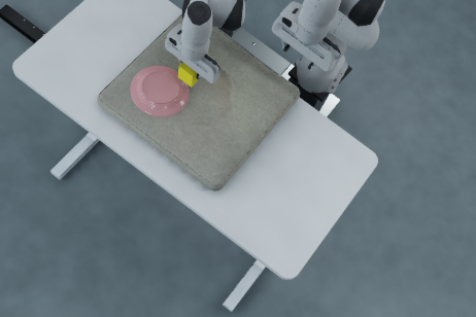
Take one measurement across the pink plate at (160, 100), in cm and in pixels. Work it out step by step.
True span ≈ 20.0 cm
Edge pixels: (130, 91), (189, 91)
Apparent span = 189 - 130 = 59 px
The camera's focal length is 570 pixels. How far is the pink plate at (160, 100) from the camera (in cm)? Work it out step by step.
Distance = focal length × true span / apparent span = 570 × 20.0 / 59 = 193.2 cm
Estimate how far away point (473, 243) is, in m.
2.863
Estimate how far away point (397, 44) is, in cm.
316.5
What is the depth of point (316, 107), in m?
2.292
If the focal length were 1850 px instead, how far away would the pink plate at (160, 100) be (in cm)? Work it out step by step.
Distance = focal length × true span / apparent span = 1850 × 20.0 / 59 = 627.1 cm
